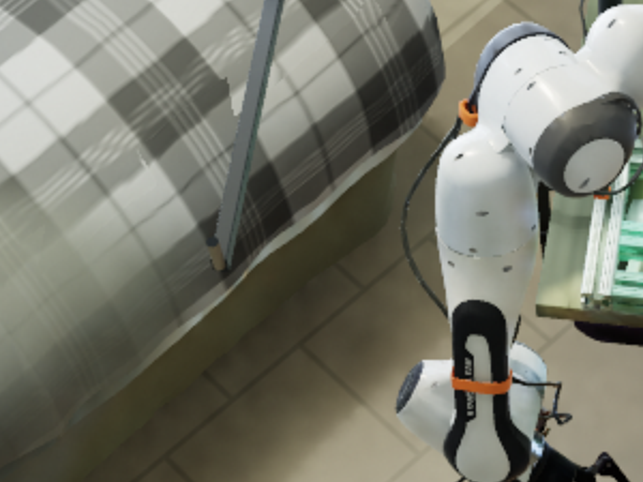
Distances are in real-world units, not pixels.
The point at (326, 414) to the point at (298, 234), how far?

0.31 meters.

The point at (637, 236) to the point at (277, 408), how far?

1.00 meters.

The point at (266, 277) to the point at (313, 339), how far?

0.19 meters.

